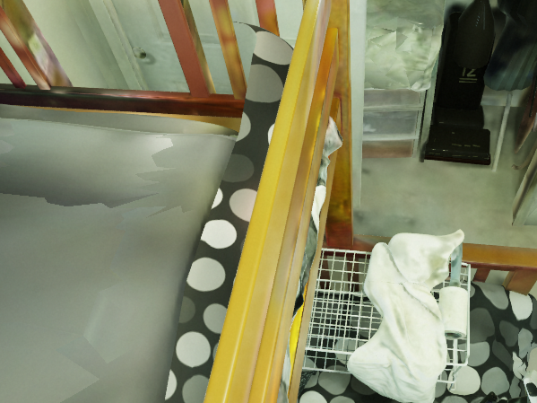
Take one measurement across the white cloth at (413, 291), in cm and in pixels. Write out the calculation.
Actual size ≈ 39.6 cm
Opposite edges: (391, 398), (425, 234)
Size in pixels = √((425 - 391)² + (398 - 234)²) = 167 px
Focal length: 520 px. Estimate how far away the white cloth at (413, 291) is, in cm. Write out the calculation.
Depth = focal length × actual size / size in pixels = 520 × 39.6 / 167 = 123.3 cm
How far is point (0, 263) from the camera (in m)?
0.651
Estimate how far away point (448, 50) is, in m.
2.604
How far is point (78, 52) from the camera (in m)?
1.964
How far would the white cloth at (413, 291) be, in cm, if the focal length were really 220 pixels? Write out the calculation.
Depth = focal length × actual size / size in pixels = 220 × 39.6 / 167 = 52.2 cm
